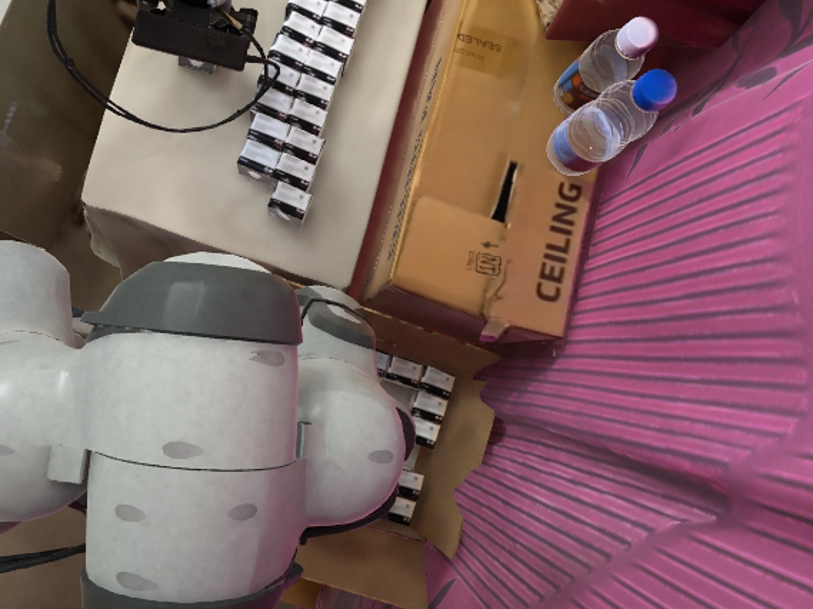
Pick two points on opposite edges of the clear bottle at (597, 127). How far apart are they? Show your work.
Real size ~ 5.7 cm
Edges: (581, 105), (617, 154)
Apparent size = sqrt((617 - 581)**2 + (154 - 105)**2) = 61 px
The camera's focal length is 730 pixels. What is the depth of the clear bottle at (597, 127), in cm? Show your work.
Depth = focal length * real size / apparent size = 730 * 5.7 / 61 = 68.2 cm
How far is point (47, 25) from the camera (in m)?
0.76
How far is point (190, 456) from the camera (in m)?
0.35
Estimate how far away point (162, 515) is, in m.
0.35
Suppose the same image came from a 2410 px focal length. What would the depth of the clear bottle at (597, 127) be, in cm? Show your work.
Depth = focal length * real size / apparent size = 2410 * 5.7 / 61 = 225.2 cm
